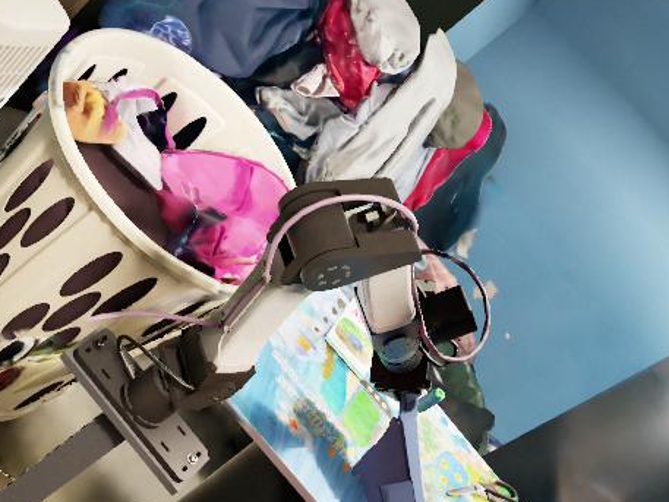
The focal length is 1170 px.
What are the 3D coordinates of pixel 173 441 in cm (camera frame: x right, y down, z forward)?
(-19.2, 22.6, 138.2)

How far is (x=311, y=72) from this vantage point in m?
2.018

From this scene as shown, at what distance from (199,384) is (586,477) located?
2.869ft

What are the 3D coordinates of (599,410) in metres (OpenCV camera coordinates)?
(0.439, 0.265, 1.938)

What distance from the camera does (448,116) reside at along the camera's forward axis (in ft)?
6.852

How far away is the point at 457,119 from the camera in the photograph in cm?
208.9

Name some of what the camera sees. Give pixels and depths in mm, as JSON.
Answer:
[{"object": "blue-grey cloth", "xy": [394, 489], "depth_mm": 1583}, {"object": "light grey garment", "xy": [398, 125], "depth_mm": 1975}, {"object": "navy garment", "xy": [246, 5], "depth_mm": 1881}]

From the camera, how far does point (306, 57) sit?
201.1 cm

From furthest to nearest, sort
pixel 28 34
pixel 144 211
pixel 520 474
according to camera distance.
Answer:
pixel 520 474 → pixel 144 211 → pixel 28 34

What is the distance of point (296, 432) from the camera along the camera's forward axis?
5.242ft

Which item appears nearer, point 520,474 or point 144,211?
point 144,211

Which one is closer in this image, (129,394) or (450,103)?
(129,394)

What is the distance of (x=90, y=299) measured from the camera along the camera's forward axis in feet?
5.430

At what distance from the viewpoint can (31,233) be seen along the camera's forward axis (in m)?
1.626

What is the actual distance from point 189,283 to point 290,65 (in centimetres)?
55.6

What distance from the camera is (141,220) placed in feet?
5.715

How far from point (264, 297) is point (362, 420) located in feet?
1.872

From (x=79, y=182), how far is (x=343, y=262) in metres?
0.543
